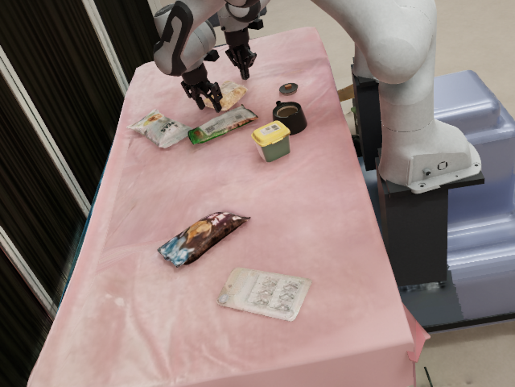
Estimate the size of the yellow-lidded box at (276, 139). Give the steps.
Real span ≈ 9.6 cm
Endpoints: (257, 148), (290, 133)
Apparent span = √((290 − 257)² + (148 − 133)²) = 36 px
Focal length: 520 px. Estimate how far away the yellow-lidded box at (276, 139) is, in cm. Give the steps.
Distance from the camera = focal length × real span ÷ apparent span = 520 × 9.6 ÷ 36 = 138.7 cm
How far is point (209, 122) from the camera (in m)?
1.517
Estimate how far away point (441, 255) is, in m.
1.302
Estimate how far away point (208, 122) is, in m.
1.521
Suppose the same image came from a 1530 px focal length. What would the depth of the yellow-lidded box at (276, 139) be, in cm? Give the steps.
Distance from the camera = focal length × real span ÷ apparent span = 1530 × 9.6 ÷ 36 = 408.0 cm
